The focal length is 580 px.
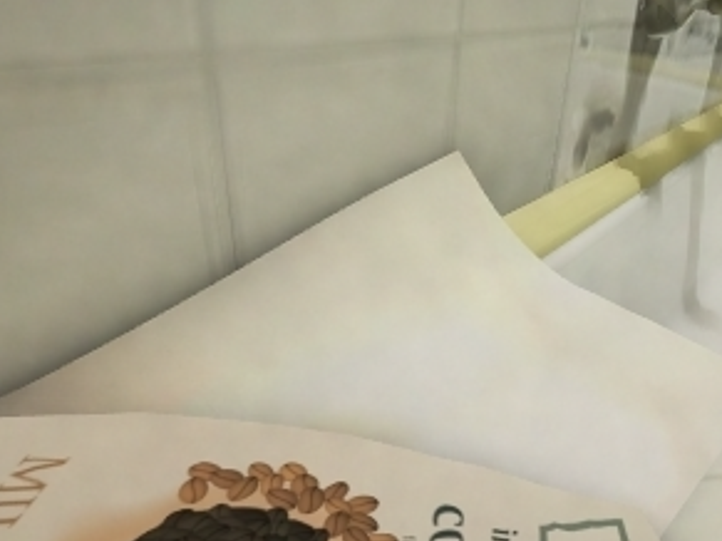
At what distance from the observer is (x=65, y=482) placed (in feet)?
0.408

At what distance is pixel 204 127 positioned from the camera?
17.2 centimetres

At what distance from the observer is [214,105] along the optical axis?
17.2cm

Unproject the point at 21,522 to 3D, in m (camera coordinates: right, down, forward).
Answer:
(-0.055, 0.044, 0.117)

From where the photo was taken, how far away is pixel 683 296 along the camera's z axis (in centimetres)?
51.6

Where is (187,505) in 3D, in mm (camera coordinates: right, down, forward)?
(-30, 45, 122)

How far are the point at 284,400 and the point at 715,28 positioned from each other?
0.525 meters

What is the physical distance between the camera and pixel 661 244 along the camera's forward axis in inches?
17.09

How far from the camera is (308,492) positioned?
0.127 meters

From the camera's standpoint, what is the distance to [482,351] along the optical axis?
0.192 m

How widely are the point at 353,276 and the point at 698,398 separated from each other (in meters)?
0.122

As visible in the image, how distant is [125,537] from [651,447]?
13.1 cm

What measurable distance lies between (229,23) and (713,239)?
1.885 feet

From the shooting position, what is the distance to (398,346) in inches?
7.41

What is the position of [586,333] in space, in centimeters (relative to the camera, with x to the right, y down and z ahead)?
(8.7, 2.4, 20.4)

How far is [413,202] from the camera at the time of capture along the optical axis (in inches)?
9.01
